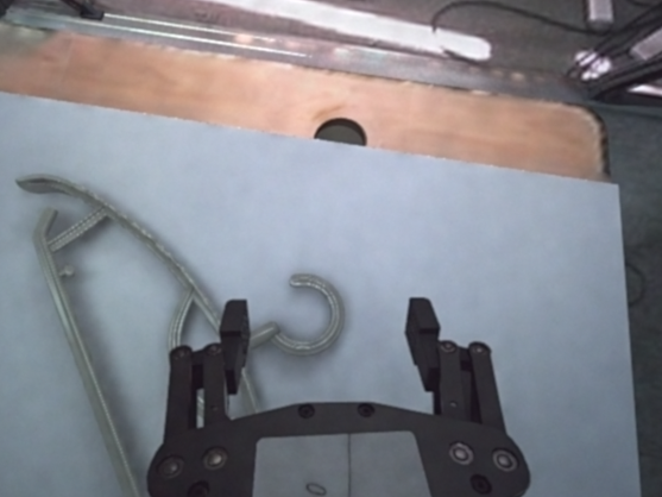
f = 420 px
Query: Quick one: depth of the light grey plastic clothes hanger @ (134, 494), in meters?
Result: about 0.26 m
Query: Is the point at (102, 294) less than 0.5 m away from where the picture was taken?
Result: yes
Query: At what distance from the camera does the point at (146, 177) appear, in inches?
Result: about 14 in
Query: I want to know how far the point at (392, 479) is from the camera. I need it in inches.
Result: about 4 in
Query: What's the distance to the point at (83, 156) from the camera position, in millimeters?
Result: about 372 mm
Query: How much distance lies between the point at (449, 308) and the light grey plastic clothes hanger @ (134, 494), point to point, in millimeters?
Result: about 252 mm
